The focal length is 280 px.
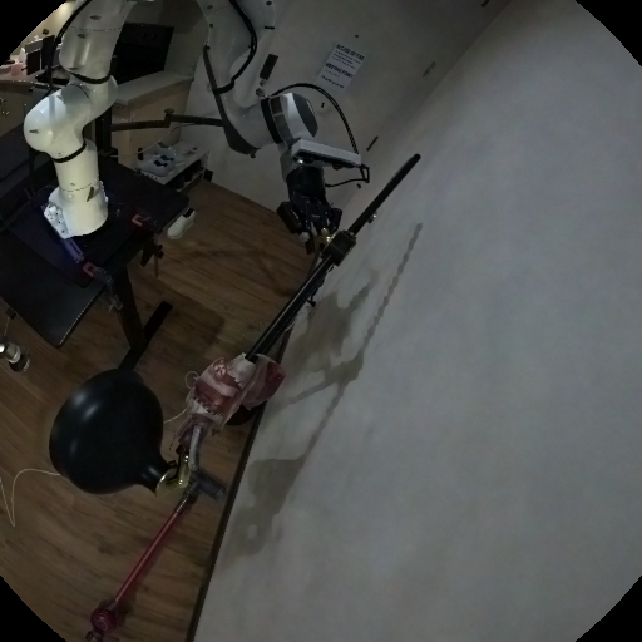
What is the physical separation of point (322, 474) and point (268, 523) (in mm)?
304

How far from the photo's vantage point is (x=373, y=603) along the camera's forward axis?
0.228 m

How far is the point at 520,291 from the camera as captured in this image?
289mm

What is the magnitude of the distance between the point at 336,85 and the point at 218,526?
8.186 feet

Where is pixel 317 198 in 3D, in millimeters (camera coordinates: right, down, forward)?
(-6, -240, 519)

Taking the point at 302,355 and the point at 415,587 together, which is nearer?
the point at 415,587

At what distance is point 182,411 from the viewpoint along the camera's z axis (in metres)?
1.238

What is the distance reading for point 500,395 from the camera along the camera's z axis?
260 millimetres

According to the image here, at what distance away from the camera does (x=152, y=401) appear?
33.0 centimetres

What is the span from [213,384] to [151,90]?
70.97 inches

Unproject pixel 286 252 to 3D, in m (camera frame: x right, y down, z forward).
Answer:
(-0.256, -0.507, 2.040)

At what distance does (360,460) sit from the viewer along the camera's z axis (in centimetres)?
44.5

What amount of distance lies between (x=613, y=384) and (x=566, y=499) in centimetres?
10.4

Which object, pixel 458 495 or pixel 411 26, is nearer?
pixel 458 495

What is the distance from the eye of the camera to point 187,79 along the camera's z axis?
4.109ft

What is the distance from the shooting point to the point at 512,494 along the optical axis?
0.186 metres

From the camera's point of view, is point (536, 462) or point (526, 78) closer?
point (536, 462)
